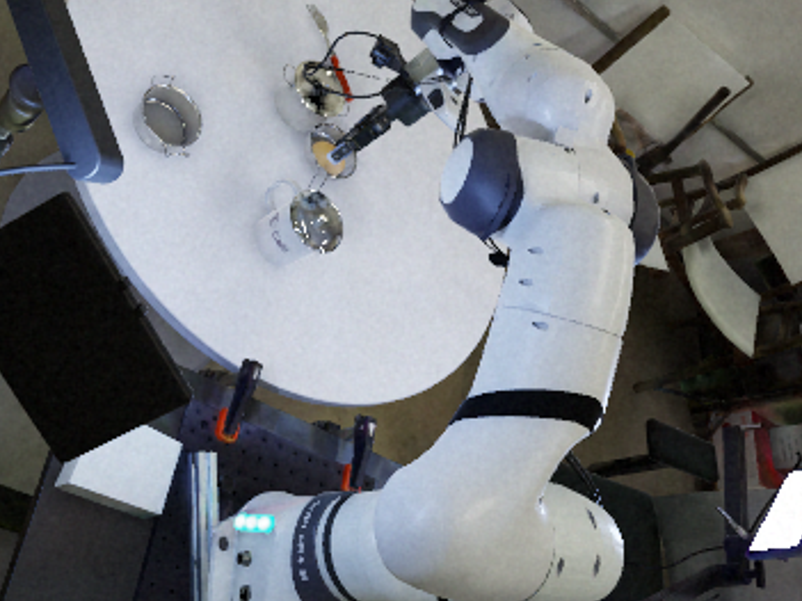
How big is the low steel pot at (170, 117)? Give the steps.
Physical size ≈ 9.8 cm
Edges: (137, 104), (198, 135)
Apparent size = sqrt((198 - 137)^2 + (135 - 104)^2) = 68 px
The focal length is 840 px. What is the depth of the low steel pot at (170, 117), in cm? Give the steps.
Distance = focal length * physical size / apparent size = 840 * 9.8 / 68 = 121.1 cm
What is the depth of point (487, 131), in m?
0.806
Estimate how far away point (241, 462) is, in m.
1.036
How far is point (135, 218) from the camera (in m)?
1.127
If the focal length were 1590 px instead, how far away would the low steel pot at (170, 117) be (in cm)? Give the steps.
Distance = focal length * physical size / apparent size = 1590 * 9.8 / 68 = 229.1 cm
